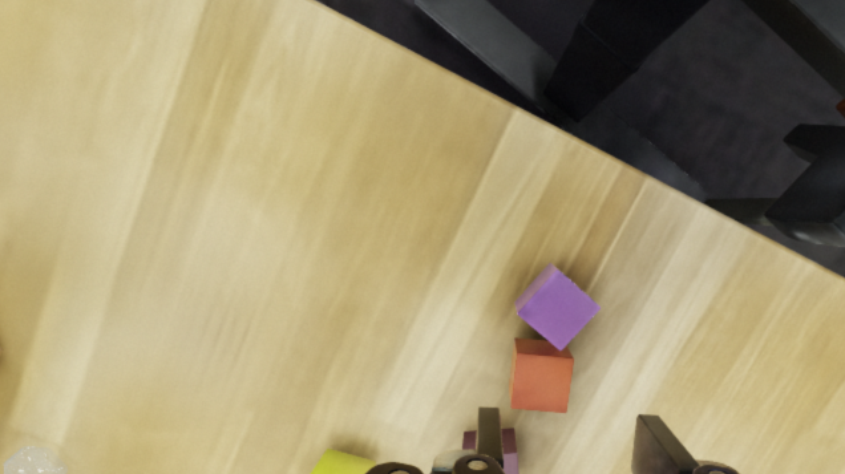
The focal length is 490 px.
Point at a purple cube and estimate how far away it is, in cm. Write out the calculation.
Position in the image: (569, 312)
Opposite edges: (535, 330), (576, 284)
Size in pixels = √((576 - 535)² + (330 - 284)²) = 62 px
Real size ≈ 2.6 cm
Depth = focal length · real size / size in pixels = 490 · 2.6 / 62 = 20.5 cm
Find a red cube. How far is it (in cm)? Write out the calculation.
Position in the image: (545, 391)
Opposite edges: (510, 372), (570, 378)
Size in pixels = √((570 - 510)² + (378 - 372)²) = 60 px
Real size ≈ 2.7 cm
Depth = focal length · real size / size in pixels = 490 · 2.7 / 60 = 22.1 cm
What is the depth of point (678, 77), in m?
0.90
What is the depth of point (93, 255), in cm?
22.7
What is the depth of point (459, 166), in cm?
21.9
